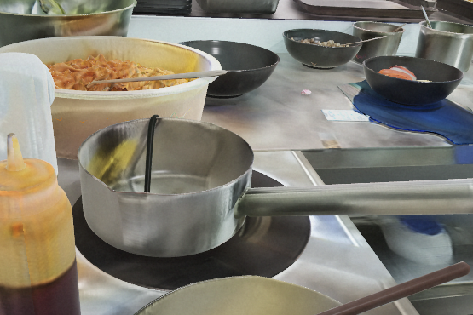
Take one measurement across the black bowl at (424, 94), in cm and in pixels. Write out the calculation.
Actual span: about 17.6 cm
Edges: (364, 76), (457, 86)
Span in pixels = sqrt((457 - 364)^2 + (86 - 76)^2) = 94 px
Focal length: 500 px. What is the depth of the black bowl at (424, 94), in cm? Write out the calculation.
Distance from the camera = focal length * actual span / span in pixels = 500 * 17.6 / 94 = 93.6 cm
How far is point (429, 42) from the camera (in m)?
1.275
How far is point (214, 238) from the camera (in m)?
0.537
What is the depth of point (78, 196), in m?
0.642
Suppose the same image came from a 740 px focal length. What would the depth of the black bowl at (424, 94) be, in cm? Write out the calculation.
Distance from the camera = focal length * actual span / span in pixels = 740 * 17.6 / 94 = 138.6 cm
